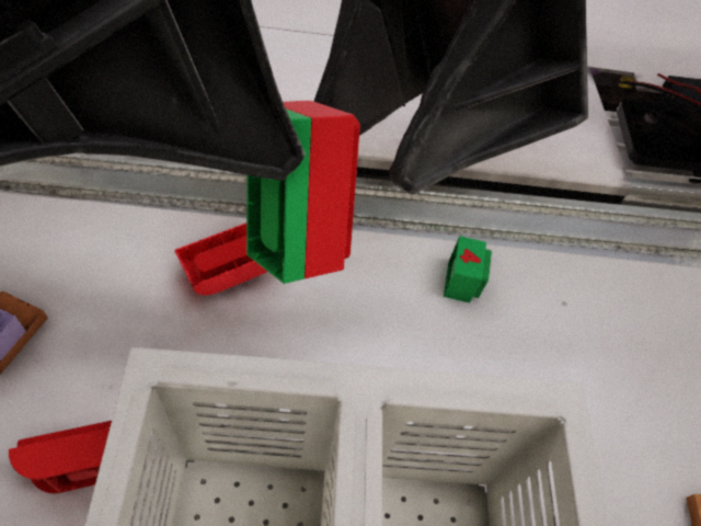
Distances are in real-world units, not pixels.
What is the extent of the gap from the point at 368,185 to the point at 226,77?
0.318 m

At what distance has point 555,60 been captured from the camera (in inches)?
9.24

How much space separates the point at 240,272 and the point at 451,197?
0.647 ft

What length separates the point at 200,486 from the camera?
0.326 meters

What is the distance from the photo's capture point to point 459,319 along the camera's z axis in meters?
0.424

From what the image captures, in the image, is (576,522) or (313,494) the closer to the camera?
(576,522)

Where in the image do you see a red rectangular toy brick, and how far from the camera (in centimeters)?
[221, 258], 40.5 centimeters

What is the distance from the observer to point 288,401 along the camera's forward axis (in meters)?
0.251

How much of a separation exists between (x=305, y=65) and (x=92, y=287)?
26.8 cm

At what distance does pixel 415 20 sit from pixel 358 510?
0.707ft

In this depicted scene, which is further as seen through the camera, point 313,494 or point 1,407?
point 1,407

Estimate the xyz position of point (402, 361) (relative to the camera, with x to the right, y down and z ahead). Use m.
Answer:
(0.034, 0.064, 0.403)

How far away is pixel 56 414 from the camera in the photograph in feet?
1.183

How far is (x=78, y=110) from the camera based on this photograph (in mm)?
168

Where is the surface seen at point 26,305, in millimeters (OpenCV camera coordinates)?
(-199, 26, 381)

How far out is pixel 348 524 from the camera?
0.722 ft

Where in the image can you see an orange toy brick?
[9, 302]

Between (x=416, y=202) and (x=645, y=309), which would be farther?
(x=416, y=202)

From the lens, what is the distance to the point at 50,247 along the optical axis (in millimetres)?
422
